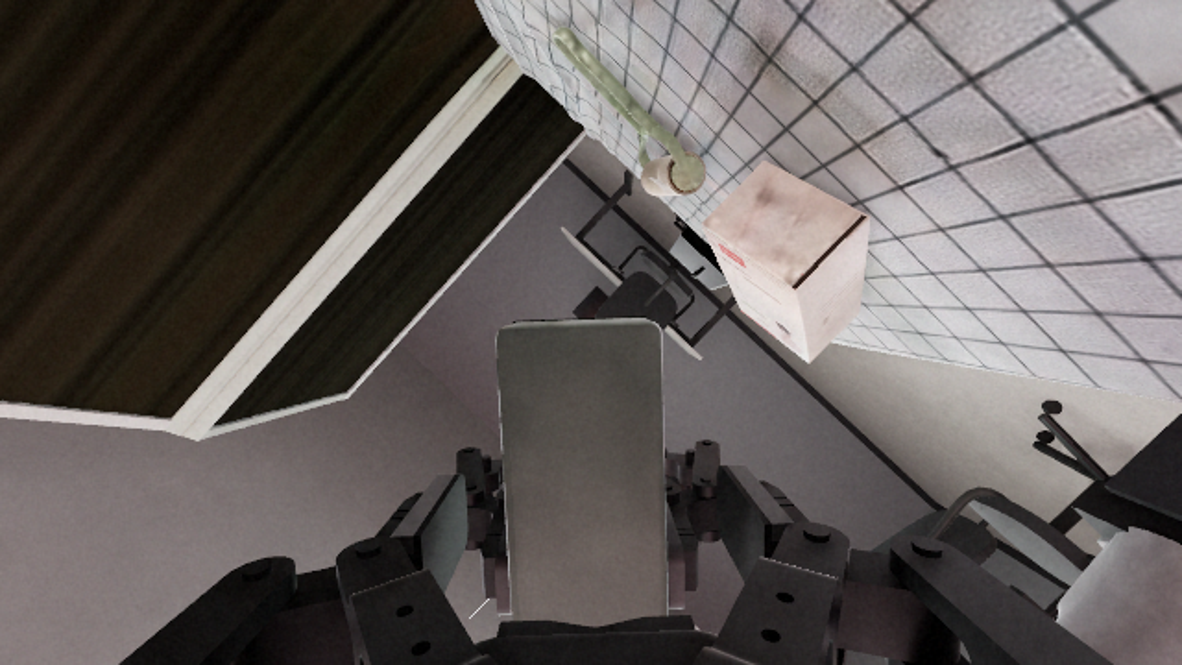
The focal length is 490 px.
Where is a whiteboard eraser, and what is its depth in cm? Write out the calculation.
Location: (588, 372)
Opposite edges: (502, 475), (664, 469)
Size in the image = √((664 - 502)² + (475 - 469)²) = 162 px
Real size ≈ 4.8 cm
Distance = focal length · real size / size in the image = 490 · 4.8 / 162 = 14.5 cm
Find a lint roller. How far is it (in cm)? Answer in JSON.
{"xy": [680, 178], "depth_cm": 51.1}
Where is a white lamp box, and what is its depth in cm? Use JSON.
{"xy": [798, 235], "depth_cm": 37.5}
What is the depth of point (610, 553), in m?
0.15
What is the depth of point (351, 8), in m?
0.78
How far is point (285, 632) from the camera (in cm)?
8.9
